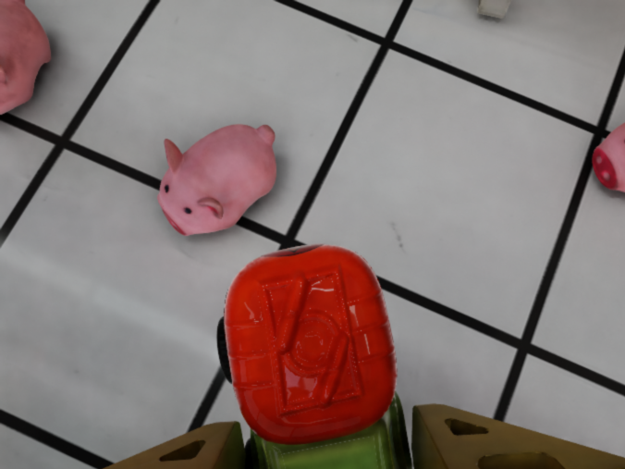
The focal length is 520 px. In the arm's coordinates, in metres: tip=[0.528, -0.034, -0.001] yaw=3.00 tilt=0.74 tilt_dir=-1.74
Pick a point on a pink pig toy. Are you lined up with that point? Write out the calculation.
Pink pig toy: pixel (241, 153)
Where the gripper would land if lowered straight down: (326, 434)
Offset right in the picture ≈ -0.024 m
Offset up in the picture ≈ 0.092 m
Picture right, in the arm's axes = (cos(yaw), sin(yaw)) = (cos(3.00), sin(3.00)) = (-0.990, 0.141)
Picture up, in the arm's axes = (-sin(yaw), cos(yaw)) = (-0.141, -0.990)
Move = offset right × picture right + offset up × picture up = -0.024 × (-0.990, 0.141) + 0.092 × (-0.141, -0.990) = (0.011, -0.094) m
New position = tip + move = (0.528, -0.034) + (0.011, -0.094) = (0.539, -0.128) m
Distance to move = √(0.011² + (-0.094)²) = 0.095 m
Lined up (within 0.02 m)? 0.095 ≥ 0.02, so no
